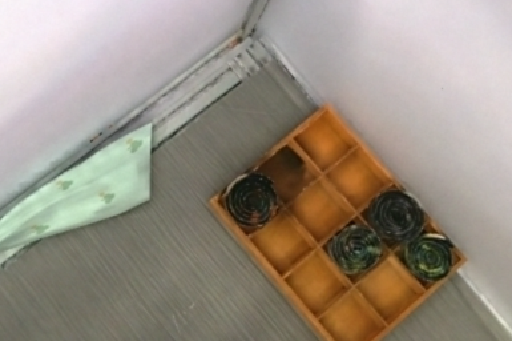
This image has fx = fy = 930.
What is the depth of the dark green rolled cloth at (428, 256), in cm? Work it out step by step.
Actual span ≈ 8.6 cm
Opposite edges: (399, 254), (453, 259)
Apparent span = √((453 − 399)² + (259 − 254)²) = 54 px
Depth = focal length × actual span ÷ apparent span = 930 × 8.6 ÷ 54 = 148.1 cm
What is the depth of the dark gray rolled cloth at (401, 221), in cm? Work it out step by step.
Actual span ≈ 8.9 cm
Opposite edges: (377, 197), (417, 236)
Apparent span = √((417 − 377)² + (236 − 197)²) = 56 px
Depth = focal length × actual span ÷ apparent span = 930 × 8.9 ÷ 56 = 147.8 cm
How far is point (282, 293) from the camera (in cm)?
156.4
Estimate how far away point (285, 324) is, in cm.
155.2
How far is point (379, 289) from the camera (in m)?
1.563
